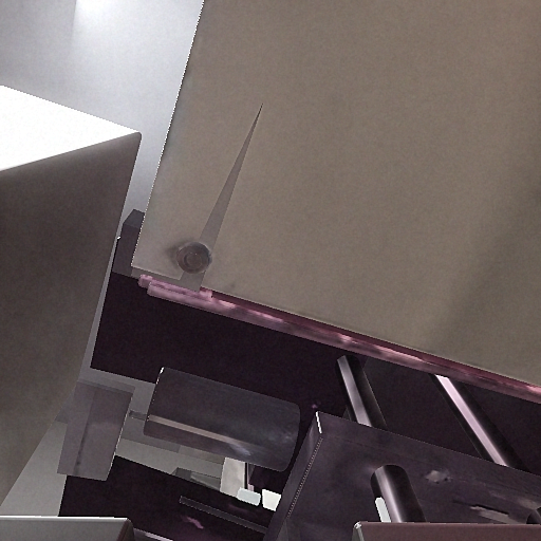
How far is the point at 504,37 from me, looking through this camera, in m? Roughly is fine.
about 0.13 m

So how far is the point at 344,115 from the point at 242,62, in m? Roughly is fine.
about 0.03 m

How far does the point at 522,31 lie from the point of view of this shot, in m? Roughly is fine.
about 0.13 m

Which is closest to the camera between the point at 242,62 and the point at 5,439?
the point at 242,62

Looking at this photo, what's the depth of the point at 344,115, in m? Roughly is fine.
about 0.14 m

From the camera's point of view, is the point at 308,145 or the point at 191,303 farther away?
the point at 191,303

